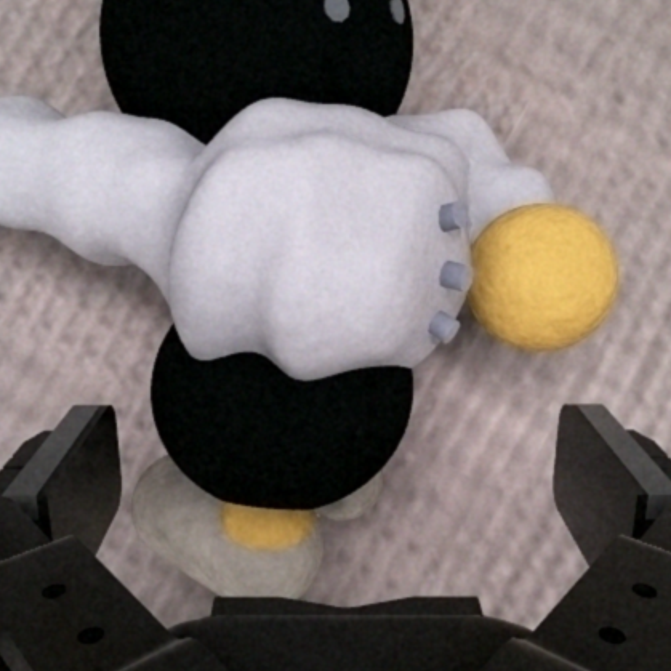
How far is point (644, 220) away from point (229, 77), in m? approximately 0.13 m
Range to point (375, 522), in m? approximately 0.22 m
What's the z-distance of point (644, 220) from the camera, in m? approximately 0.23 m
Compute the norm of the vector from point (577, 426) to point (61, 543). (in m) approximately 0.09 m
Estimate how far point (375, 522) lies from point (644, 74) in the physical scene. (in m) approximately 0.15 m
Tell me how far into the scene point (357, 136) sits, measured from the camera. (in m) approximately 0.15 m
